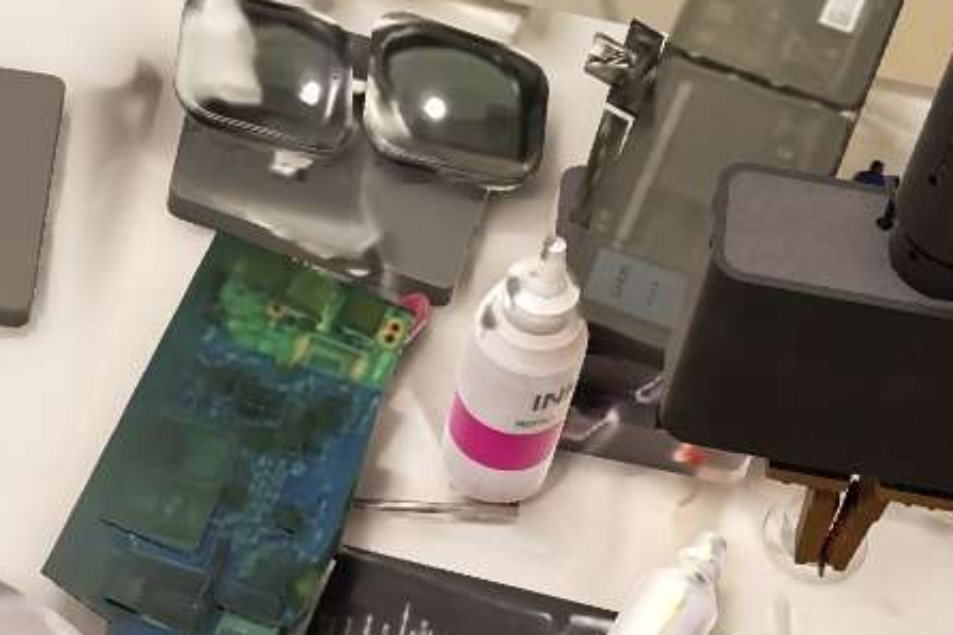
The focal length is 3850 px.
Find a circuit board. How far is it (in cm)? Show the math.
Position in the image: (231, 465)
Endpoints: (100, 456), (324, 572)
Span in the image = √((324 − 100)² + (572 − 456)²) = 252 px
Physical span ≈ 8.8 cm
Depth = focal length × physical span ÷ span in the image = 3850 × 8.8 ÷ 252 = 134.4 cm
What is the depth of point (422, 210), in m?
1.44
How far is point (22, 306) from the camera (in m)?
1.39
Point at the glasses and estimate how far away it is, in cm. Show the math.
Position in the image: (460, 101)
Endpoints: (177, 55), (546, 117)
Span in the image = √((546 − 177)² + (117 − 55)²) = 374 px
Physical span ≈ 14.1 cm
Depth = focal length × physical span ÷ span in the image = 3850 × 14.1 ÷ 374 = 145.1 cm
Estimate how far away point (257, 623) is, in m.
1.30
